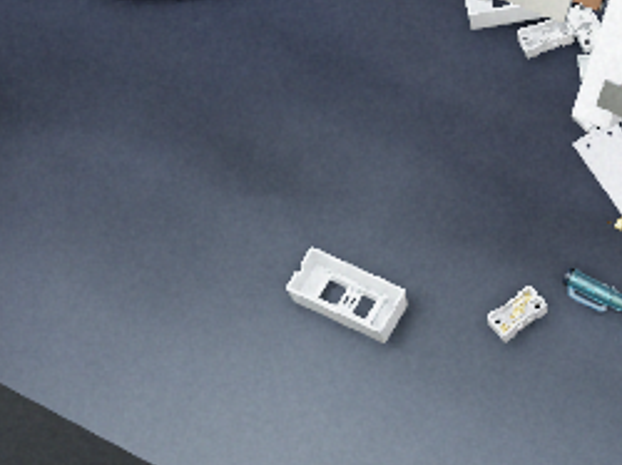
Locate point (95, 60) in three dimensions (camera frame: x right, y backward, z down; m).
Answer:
(-0.168, -1.570, -0.134)

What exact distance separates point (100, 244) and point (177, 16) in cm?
20.4

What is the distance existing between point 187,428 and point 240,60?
303 mm

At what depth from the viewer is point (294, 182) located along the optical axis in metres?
1.490

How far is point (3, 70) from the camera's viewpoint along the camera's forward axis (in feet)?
5.185

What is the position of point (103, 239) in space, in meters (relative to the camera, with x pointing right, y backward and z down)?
(-0.154, -1.495, 0.005)

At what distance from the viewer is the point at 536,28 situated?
150.6 centimetres

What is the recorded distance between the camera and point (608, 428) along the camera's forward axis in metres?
1.361

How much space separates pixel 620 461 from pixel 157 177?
1.352 ft

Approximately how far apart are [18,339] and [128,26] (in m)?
0.274

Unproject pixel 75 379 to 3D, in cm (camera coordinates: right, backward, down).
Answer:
(-16.8, -144.6, 10.5)

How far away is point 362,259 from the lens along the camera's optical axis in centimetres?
145.1

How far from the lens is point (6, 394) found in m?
0.749

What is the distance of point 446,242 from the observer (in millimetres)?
1446

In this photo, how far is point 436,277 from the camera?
56.50 inches

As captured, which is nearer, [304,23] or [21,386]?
[21,386]

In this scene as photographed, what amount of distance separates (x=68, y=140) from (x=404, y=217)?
0.272 metres

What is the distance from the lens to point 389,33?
1537 millimetres

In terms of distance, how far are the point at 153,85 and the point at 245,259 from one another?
174 millimetres
